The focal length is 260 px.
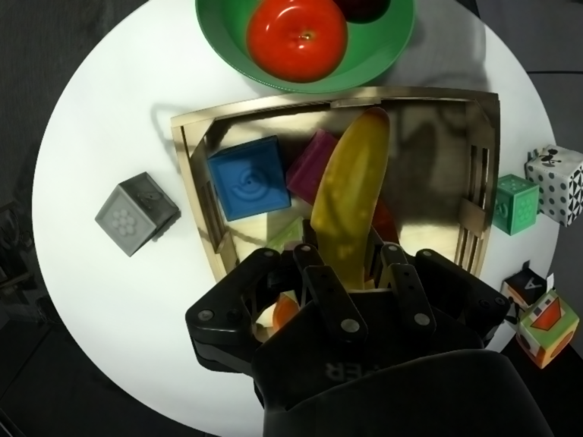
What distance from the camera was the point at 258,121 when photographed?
0.738 feet

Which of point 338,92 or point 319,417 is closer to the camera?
point 319,417

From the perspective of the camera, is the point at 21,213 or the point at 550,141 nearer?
the point at 550,141

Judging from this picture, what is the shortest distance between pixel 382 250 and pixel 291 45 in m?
0.14

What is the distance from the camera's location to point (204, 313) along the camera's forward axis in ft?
0.26

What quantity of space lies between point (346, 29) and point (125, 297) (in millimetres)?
409

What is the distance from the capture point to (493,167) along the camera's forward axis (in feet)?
0.65

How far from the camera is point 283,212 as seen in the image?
0.26 metres

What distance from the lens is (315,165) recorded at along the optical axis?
195 millimetres

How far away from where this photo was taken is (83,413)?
2.206ft

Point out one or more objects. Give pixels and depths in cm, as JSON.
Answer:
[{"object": "red fruit", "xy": [302, 47], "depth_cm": 14.0}, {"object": "blue block", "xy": [263, 171], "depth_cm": 19.3}, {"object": "yellow banana", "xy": [347, 224], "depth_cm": 13.7}, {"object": "gray block", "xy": [133, 196], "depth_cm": 20.6}]

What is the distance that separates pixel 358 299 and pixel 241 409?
0.52m

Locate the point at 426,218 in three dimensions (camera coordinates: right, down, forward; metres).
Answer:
(0.156, 0.000, 0.269)

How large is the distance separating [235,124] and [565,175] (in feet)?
1.29

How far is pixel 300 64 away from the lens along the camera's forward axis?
0.15 metres

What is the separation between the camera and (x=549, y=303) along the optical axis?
226 millimetres

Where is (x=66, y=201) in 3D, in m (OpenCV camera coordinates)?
(-0.301, -0.023, 0.249)
